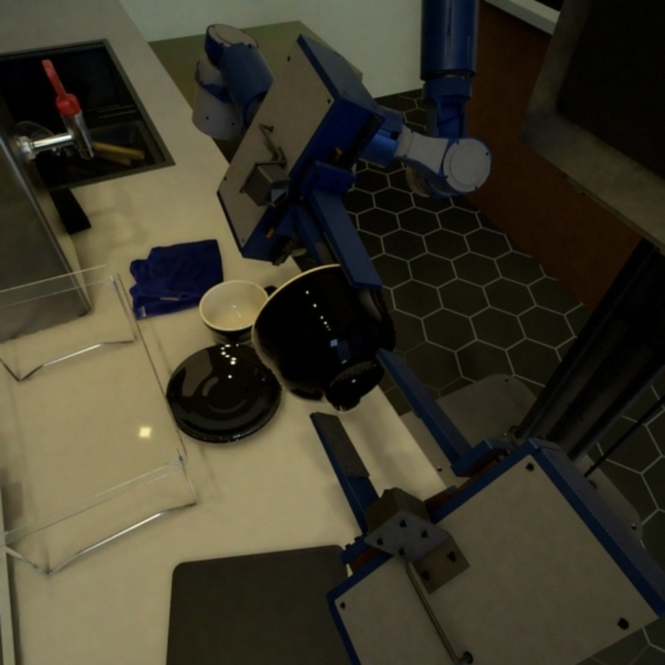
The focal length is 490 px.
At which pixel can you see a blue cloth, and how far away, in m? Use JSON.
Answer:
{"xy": [197, 263], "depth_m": 0.876}

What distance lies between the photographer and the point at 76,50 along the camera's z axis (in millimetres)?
1476

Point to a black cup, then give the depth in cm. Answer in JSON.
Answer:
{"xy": [317, 338], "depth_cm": 31.3}

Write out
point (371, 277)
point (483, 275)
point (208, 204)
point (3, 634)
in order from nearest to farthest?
point (371, 277) → point (3, 634) → point (208, 204) → point (483, 275)

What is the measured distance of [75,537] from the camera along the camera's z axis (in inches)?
23.10

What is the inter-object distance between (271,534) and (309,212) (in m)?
0.403

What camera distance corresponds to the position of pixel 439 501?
26.4 centimetres

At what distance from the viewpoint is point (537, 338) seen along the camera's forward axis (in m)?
1.974

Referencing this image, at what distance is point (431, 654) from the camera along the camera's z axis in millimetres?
243

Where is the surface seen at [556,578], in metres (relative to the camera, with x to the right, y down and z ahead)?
(0.099, 0.109, 0.218)

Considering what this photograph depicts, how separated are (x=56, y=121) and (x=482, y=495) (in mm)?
1824

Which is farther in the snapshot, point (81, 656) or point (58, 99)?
point (58, 99)

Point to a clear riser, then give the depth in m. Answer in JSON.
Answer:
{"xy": [99, 445], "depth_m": 0.523}

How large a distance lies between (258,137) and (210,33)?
15.2 cm

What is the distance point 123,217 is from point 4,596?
2.240 feet

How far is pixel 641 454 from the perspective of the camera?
5.450 ft

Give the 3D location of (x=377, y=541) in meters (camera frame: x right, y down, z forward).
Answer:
(0.022, 0.103, 0.243)

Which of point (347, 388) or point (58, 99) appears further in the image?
point (58, 99)

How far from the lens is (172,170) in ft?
3.554

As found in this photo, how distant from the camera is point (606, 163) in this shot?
0.478m
